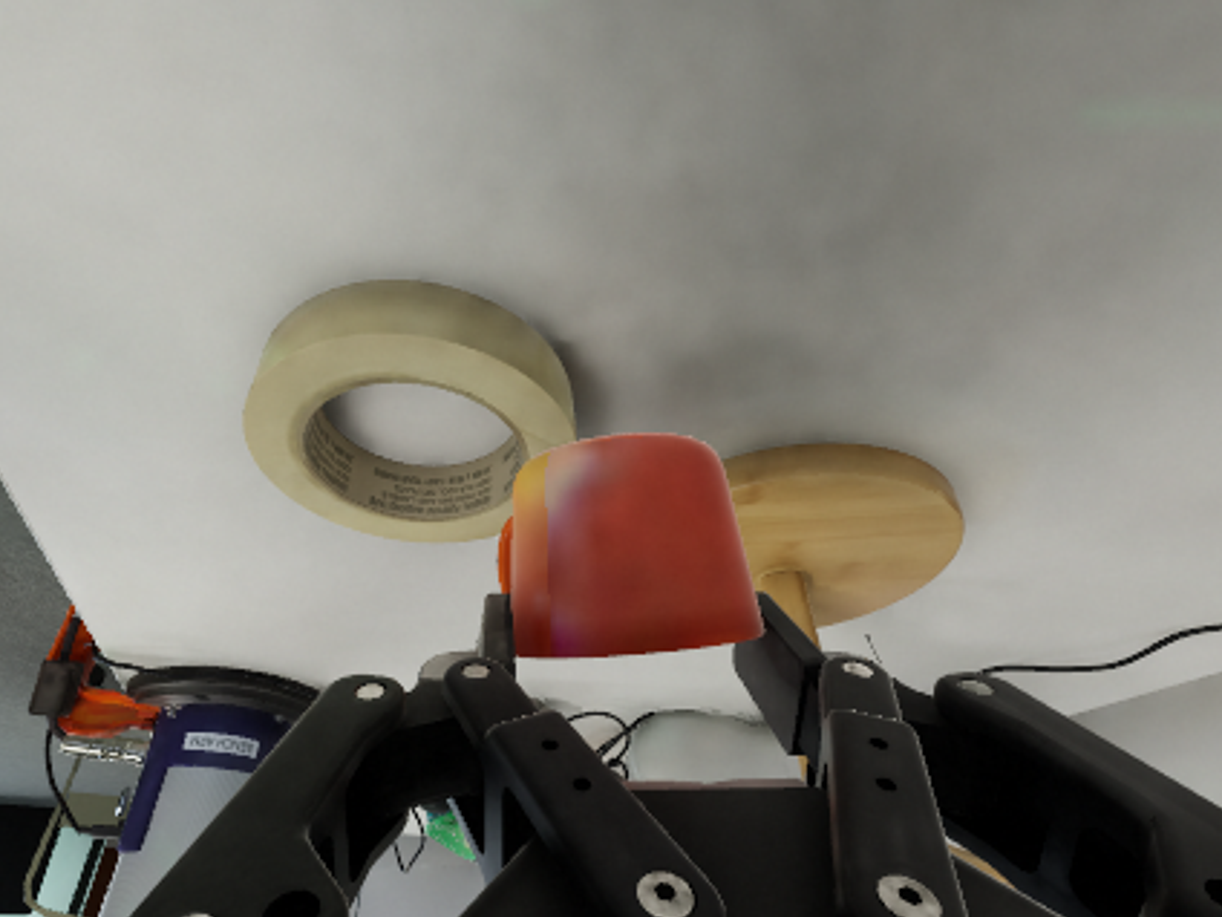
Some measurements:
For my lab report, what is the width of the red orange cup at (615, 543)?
Approx. 44mm.
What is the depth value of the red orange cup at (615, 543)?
Approx. 129mm.
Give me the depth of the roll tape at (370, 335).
Approx. 182mm.
